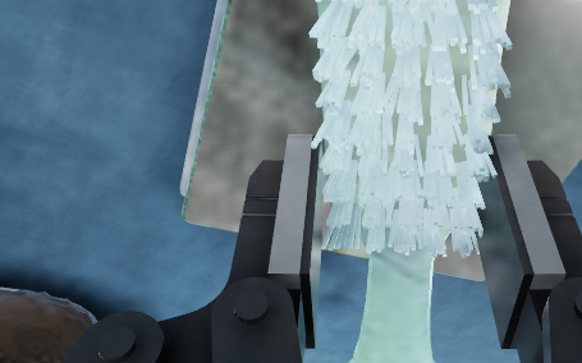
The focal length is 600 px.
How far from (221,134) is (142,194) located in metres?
0.054

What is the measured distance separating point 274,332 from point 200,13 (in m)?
0.092

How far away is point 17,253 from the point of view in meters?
0.223

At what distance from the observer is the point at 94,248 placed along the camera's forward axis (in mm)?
219

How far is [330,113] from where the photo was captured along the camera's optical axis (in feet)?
0.347

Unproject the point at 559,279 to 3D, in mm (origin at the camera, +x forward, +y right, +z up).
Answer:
(92, 43, -16)

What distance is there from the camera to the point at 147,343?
3.44 inches

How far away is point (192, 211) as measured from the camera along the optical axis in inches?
6.96

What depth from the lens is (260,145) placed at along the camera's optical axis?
15.7 centimetres

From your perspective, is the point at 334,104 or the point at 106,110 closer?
the point at 334,104

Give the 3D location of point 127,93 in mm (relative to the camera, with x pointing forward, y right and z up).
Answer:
(170, -45, 25)

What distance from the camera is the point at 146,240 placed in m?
0.214

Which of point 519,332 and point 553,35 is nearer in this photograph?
point 519,332

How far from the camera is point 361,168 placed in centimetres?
11.4

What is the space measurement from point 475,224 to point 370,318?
59 millimetres

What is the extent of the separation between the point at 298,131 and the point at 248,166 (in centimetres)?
1.9

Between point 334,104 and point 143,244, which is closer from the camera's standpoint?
point 334,104
